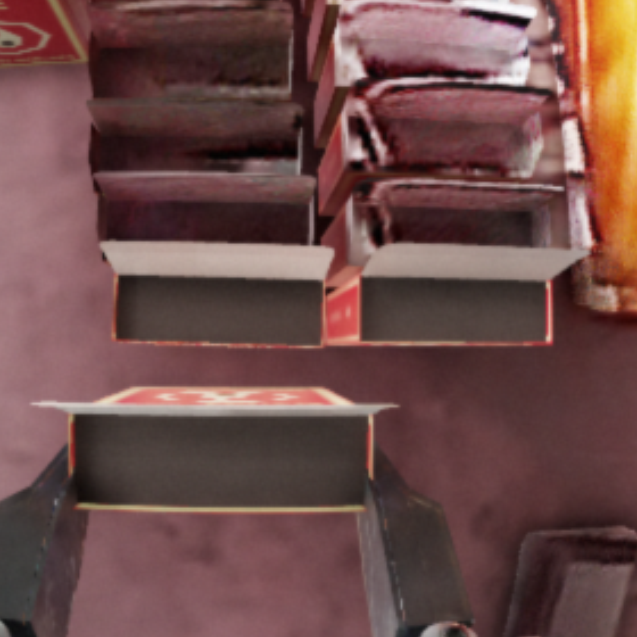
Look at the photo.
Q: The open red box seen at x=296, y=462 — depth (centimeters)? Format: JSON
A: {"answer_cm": 12.7}
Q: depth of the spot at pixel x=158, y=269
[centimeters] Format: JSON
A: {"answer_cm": 17.5}
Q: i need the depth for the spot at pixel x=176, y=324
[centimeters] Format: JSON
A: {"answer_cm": 18.2}
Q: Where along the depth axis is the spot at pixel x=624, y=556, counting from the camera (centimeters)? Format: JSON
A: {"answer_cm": 25.6}
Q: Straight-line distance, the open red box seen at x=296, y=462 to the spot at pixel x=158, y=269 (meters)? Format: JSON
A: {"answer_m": 0.074}
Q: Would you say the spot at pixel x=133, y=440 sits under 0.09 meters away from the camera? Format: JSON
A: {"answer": false}
